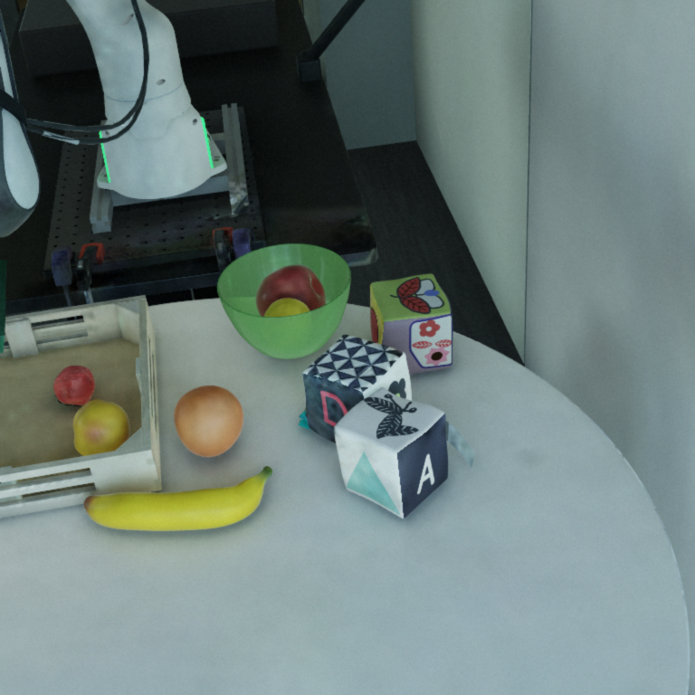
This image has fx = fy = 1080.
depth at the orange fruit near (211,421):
1081 millimetres
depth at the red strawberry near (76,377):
1172 millimetres
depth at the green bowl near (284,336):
1187 millimetres
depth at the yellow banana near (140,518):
1021 millimetres
